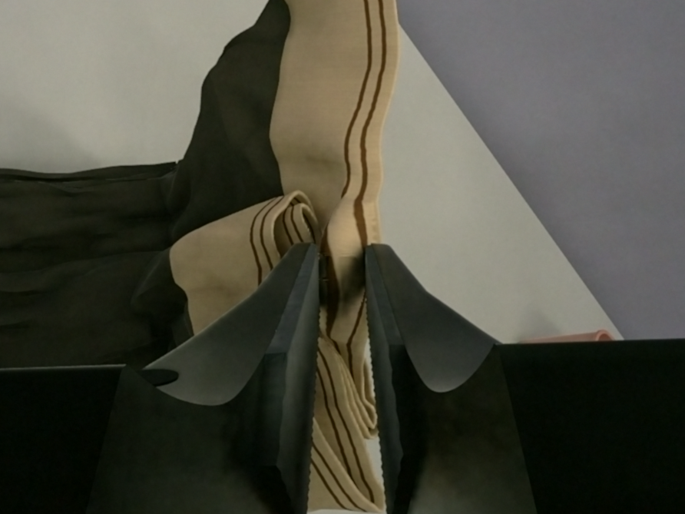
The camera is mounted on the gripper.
**Question:** Pixel (287, 403) — depth in m?
**Answer:** 0.085 m

**Question:** Taking 0.2 m as the threshold, is pixel (264, 331) beyond it from the camera? (Y/N)
**Answer:** N

**Question:** Say the depth of pixel (218, 142). (in m)
**Answer:** 0.203 m

**Question:** Calculate the distance from pixel (264, 331) to pixel (320, 18). (in m)
**Answer:** 0.112 m

**Question:** How much deeper does pixel (493, 246) sit in the image than pixel (320, 18) in m?
**Answer:** 0.393 m

**Question:** Find the depth of pixel (269, 341). (in m)
**Answer:** 0.088 m

**Question:** How much distance separates the camera from pixel (211, 302) in m?
**Answer:** 0.189 m

**Question:** What is the distance between pixel (287, 403) and pixel (493, 246), measured point to point in m?
**Answer:** 0.503 m

